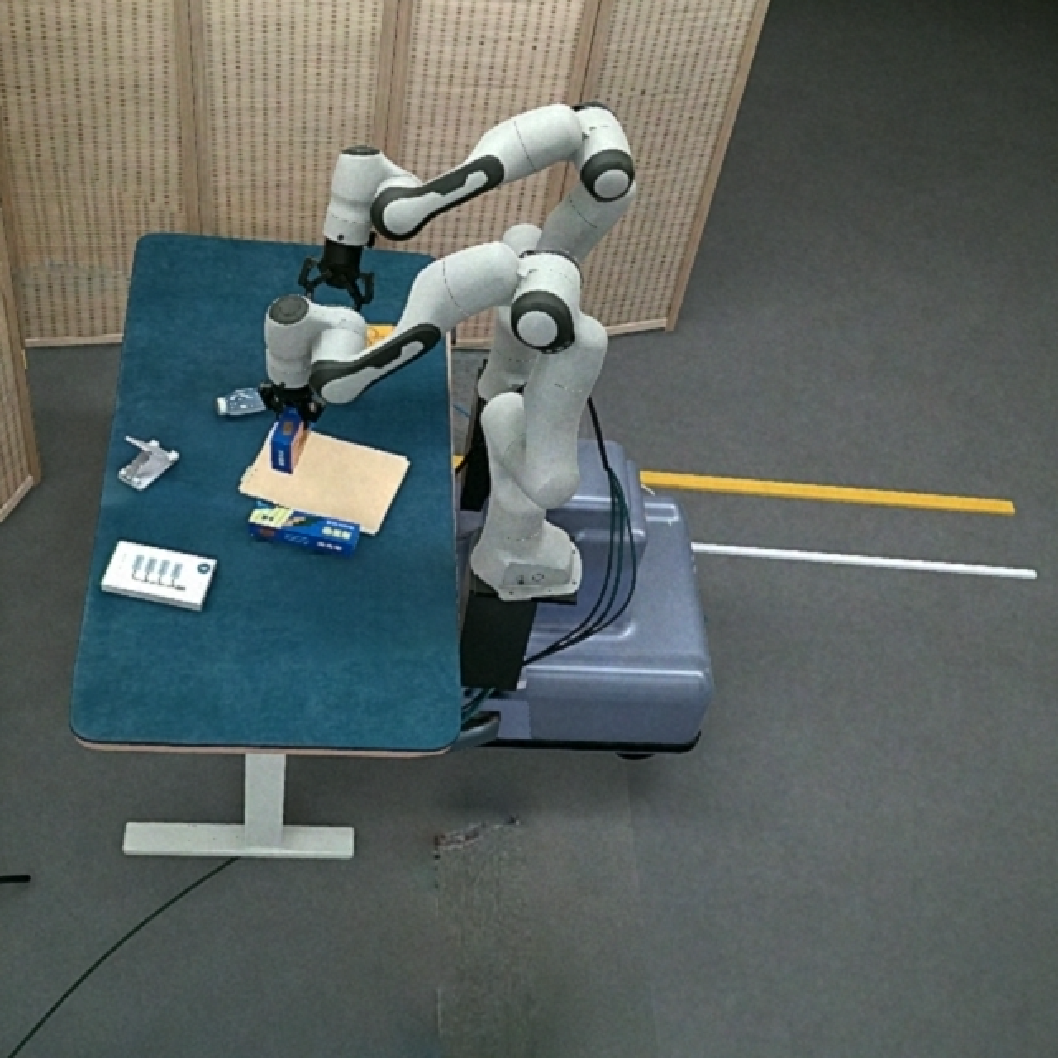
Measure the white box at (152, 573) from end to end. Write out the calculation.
Physical size ≈ 20.2 cm
Edges: (105, 564), (209, 586)
Apparent size = √((209 − 105)² + (586 − 564)²) = 106 px
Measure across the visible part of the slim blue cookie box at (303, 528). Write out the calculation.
Physical size ≈ 21.3 cm
Edges: (251, 517), (356, 541)
Apparent size = √((356 − 251)² + (541 − 517)²) = 108 px
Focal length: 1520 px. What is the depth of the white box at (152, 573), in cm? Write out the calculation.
Depth = focal length × physical size / apparent size = 1520 × 20.2 / 106 = 289.7 cm
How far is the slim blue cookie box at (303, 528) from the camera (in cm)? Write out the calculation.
Depth = focal length × physical size / apparent size = 1520 × 21.3 / 108 = 299.8 cm
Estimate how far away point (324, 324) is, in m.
2.677
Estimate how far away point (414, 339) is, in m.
2.597
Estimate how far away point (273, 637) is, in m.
2.873
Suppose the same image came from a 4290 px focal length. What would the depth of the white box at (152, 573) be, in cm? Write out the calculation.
Depth = focal length × physical size / apparent size = 4290 × 20.2 / 106 = 817.5 cm
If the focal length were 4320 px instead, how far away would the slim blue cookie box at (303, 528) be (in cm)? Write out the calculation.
Depth = focal length × physical size / apparent size = 4320 × 21.3 / 108 = 852.0 cm
